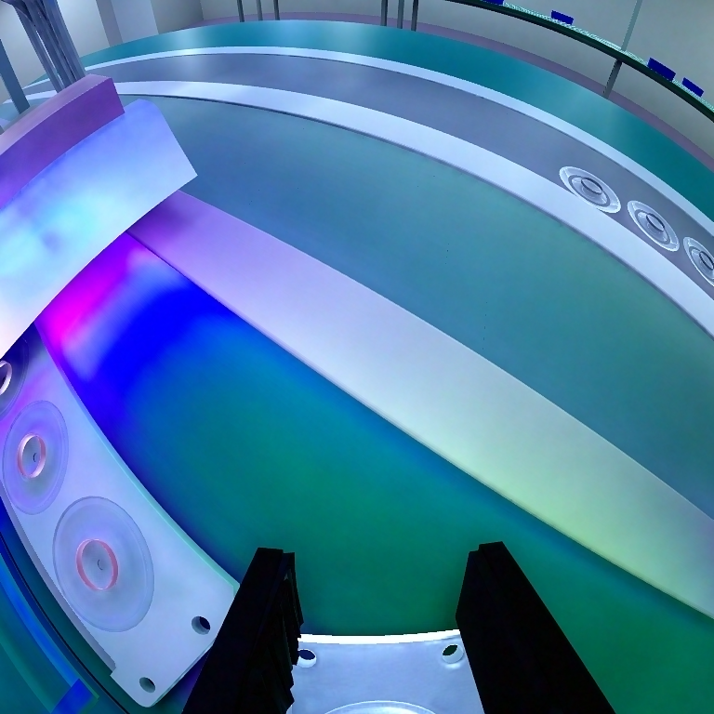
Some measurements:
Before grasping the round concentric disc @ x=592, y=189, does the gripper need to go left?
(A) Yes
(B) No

(B)

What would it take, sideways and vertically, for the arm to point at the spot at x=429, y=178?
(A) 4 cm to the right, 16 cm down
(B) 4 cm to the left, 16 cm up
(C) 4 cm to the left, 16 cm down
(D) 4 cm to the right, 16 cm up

(D)

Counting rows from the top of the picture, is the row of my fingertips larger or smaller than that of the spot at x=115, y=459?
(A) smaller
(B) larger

(B)

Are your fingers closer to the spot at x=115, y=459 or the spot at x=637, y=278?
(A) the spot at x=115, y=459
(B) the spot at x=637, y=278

(A)

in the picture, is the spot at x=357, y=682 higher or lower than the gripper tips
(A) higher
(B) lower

(B)

